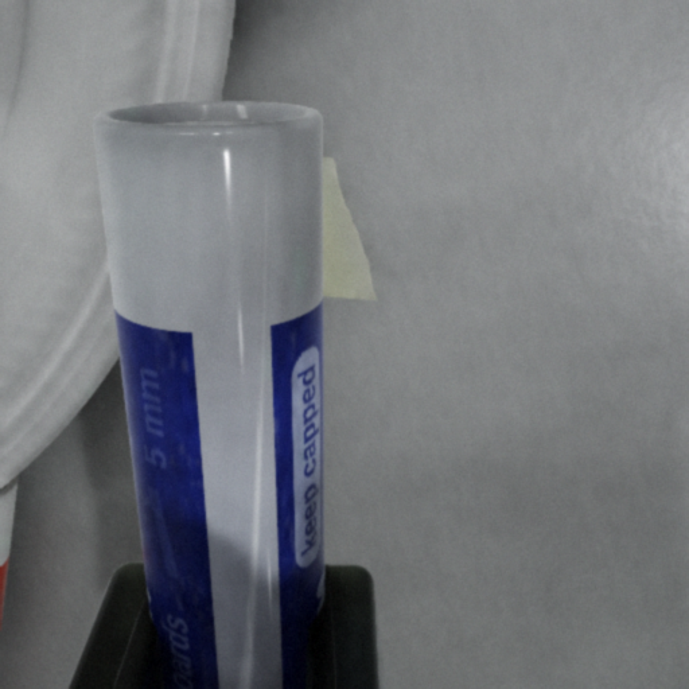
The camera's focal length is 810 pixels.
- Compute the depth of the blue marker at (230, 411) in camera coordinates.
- 64 millimetres.
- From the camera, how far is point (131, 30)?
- 103 millimetres.
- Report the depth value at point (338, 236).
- 137 millimetres.
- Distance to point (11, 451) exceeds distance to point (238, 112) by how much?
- 51 millimetres.
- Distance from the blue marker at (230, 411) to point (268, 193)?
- 18 millimetres.
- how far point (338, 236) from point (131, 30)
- 48 millimetres.
